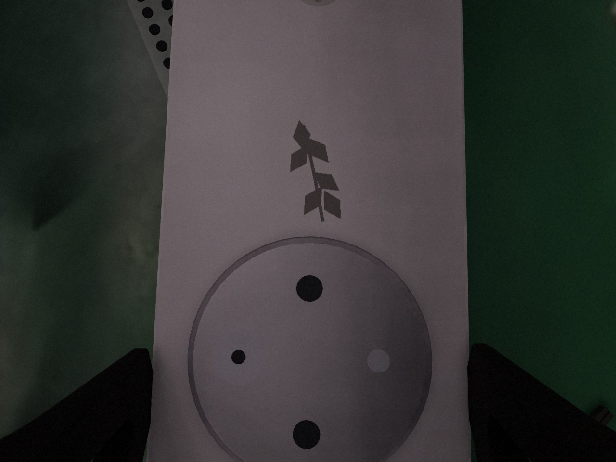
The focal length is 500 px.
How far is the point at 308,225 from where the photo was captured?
4.53 inches

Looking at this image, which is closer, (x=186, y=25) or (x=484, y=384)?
(x=484, y=384)

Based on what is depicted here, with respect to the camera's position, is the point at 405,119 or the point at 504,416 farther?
the point at 405,119

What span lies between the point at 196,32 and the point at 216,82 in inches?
0.55

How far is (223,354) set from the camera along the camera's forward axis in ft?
0.36

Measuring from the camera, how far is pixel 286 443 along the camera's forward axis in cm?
10.8

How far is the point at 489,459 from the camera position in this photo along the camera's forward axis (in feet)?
0.32

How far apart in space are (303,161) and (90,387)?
0.07 m

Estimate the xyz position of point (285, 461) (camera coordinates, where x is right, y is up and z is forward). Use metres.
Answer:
(-0.005, -0.050, 0.107)

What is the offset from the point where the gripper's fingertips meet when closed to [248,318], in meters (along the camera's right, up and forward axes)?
(-0.013, 0.011, 0.000)

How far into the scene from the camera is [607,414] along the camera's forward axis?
20.4 cm

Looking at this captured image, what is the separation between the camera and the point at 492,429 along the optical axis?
0.10 meters

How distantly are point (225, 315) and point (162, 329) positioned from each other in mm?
15

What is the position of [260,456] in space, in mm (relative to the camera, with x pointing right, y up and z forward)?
(-10, -49, 108)

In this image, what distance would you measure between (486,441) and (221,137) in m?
0.09

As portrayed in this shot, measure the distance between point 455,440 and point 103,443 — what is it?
7.1 centimetres

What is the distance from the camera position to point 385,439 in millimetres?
107

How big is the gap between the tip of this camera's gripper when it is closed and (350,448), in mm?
19

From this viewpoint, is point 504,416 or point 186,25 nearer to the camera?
point 504,416

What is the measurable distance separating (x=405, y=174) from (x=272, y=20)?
0.05 meters

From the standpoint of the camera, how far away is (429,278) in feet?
0.37

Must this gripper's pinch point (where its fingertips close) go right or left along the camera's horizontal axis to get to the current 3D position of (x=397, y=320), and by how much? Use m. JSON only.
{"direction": "right", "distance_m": 0.020}

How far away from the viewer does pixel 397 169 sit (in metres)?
0.12

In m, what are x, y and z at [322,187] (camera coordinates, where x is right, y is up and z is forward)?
(0.003, 0.010, 0.116)
